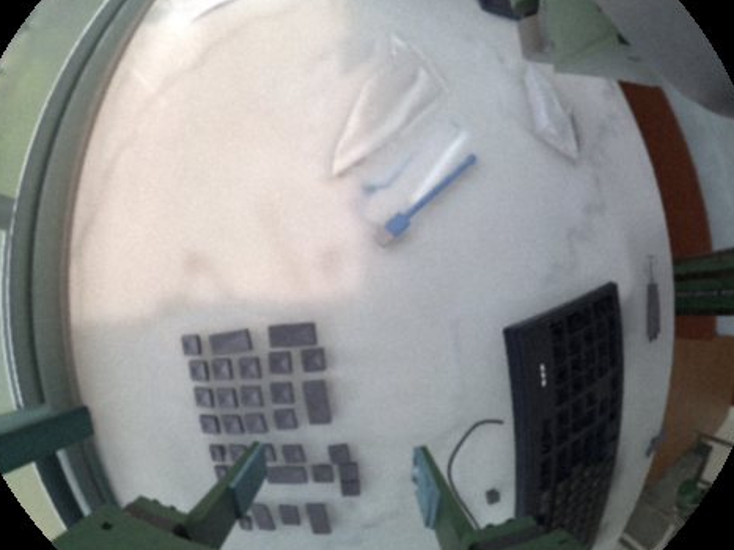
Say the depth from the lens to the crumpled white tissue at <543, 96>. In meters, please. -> 0.20 metres
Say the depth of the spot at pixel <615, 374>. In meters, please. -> 0.20 metres
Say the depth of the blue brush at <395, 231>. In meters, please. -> 0.20 metres
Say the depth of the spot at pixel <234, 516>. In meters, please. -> 0.09 metres
